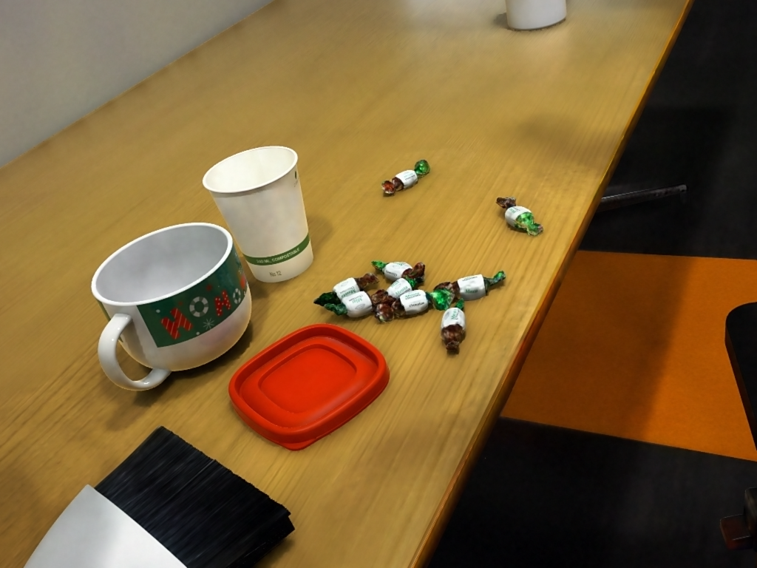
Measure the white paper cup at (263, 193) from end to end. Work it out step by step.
Actual span ≈ 12.9 cm
Edge pixels: (240, 152), (305, 269)
Span in pixels = sqrt((305 - 240)^2 + (269 - 152)^2) = 134 px
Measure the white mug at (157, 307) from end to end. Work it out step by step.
Actual span ≈ 11.8 cm
Edge pixels: (105, 326), (246, 277)
Span in pixels = sqrt((246 - 105)^2 + (326 - 277)^2) = 149 px
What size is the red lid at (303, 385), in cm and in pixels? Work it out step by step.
Actual span ≈ 11.4 cm
Edge pixels: (248, 425), (368, 341)
Span in pixels = sqrt((368 - 248)^2 + (425 - 341)^2) = 146 px
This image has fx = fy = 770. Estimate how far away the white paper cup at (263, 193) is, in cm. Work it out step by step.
Distance = focal length * actual span / span in pixels = 770 * 12.9 / 134 = 74.1 cm
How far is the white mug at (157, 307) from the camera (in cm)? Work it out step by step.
Distance = focal length * actual span / span in pixels = 770 * 11.8 / 149 = 61.0 cm
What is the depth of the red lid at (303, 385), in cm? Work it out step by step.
Distance = focal length * actual span / span in pixels = 770 * 11.4 / 146 = 60.1 cm
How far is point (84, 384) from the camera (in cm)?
66.6
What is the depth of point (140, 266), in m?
0.68
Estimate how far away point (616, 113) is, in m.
0.88
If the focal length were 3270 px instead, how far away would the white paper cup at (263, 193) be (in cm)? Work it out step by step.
Distance = focal length * actual span / span in pixels = 3270 * 12.9 / 134 = 314.8 cm
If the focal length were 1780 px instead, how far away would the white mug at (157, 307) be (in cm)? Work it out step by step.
Distance = focal length * actual span / span in pixels = 1780 * 11.8 / 149 = 141.0 cm
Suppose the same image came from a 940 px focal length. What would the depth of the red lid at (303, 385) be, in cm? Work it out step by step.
Distance = focal length * actual span / span in pixels = 940 * 11.4 / 146 = 73.4 cm
